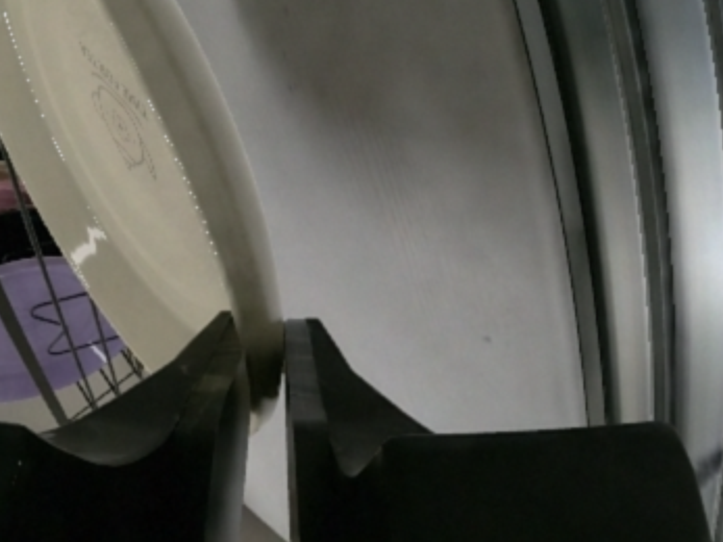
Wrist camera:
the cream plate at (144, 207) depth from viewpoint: 20.9 centimetres
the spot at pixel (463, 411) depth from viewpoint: 28.8 centimetres
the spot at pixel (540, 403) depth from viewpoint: 24.3 centimetres
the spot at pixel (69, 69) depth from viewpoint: 19.6 centimetres
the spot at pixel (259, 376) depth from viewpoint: 12.7 centimetres
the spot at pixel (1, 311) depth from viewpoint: 34.6 centimetres
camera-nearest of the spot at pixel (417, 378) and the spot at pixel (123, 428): The spot at pixel (123, 428)
